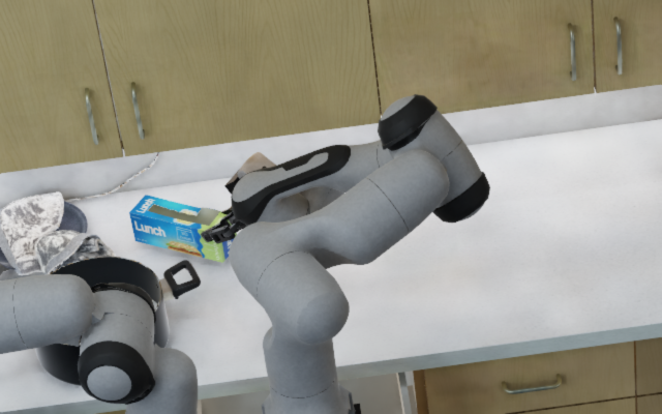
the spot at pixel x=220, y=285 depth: 4.03m
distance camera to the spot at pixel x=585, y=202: 4.11m
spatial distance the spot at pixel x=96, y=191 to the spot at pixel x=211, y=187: 0.23m
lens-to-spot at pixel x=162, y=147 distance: 3.81m
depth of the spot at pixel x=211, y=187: 4.27m
